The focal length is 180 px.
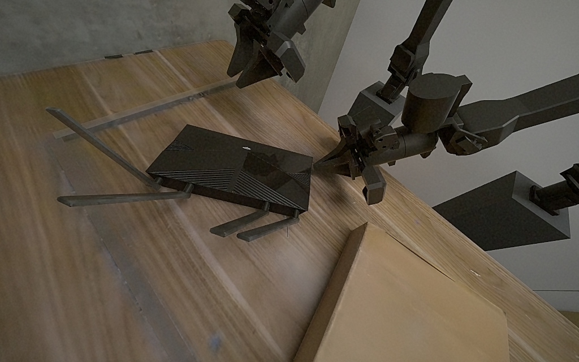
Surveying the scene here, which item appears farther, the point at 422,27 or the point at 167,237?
the point at 422,27

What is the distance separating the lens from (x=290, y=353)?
0.735 feet

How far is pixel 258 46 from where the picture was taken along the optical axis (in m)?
0.259

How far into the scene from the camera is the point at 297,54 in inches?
9.71

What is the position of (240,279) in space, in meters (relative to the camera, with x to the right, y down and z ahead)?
(-0.070, 0.142, 0.254)

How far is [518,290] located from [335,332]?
0.399 m

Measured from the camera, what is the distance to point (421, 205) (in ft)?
1.267

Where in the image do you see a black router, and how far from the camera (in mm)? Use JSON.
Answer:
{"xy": [229, 168], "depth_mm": 303}

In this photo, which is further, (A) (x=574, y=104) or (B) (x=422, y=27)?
(B) (x=422, y=27)

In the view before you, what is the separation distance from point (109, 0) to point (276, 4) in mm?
425

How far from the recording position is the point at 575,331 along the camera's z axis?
307 mm

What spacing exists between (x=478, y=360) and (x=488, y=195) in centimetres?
53.1

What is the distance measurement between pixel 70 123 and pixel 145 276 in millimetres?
195

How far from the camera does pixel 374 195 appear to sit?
0.904ft

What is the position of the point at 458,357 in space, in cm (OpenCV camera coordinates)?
(19.6, 20.4, 20.5)

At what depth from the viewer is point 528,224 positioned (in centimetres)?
46.4

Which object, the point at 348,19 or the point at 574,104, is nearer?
the point at 574,104

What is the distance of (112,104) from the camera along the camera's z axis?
36.8 centimetres
